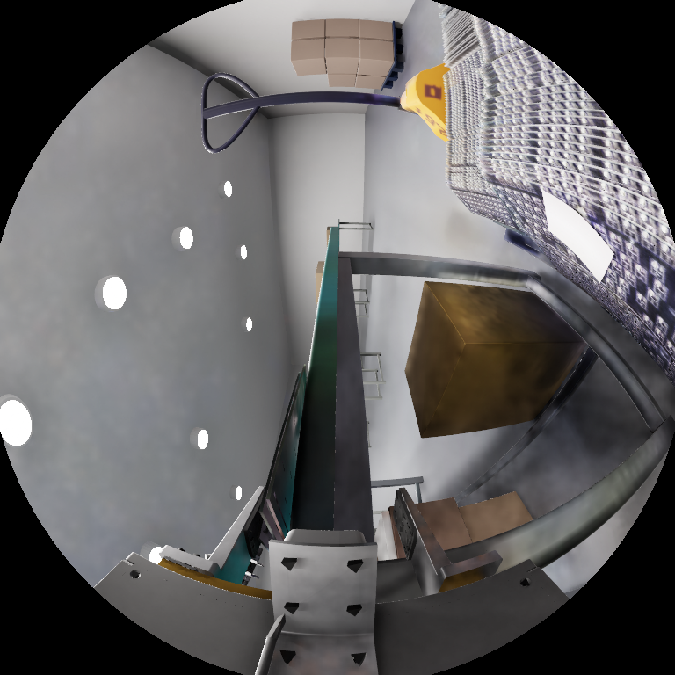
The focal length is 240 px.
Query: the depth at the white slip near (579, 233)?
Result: Around 12.9 cm
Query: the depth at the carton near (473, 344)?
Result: Around 44.2 cm
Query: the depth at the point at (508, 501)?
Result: Around 62.4 cm
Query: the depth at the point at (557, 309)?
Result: Around 51.3 cm
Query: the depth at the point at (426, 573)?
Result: Around 6.5 cm
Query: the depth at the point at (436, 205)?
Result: Around 154.6 cm
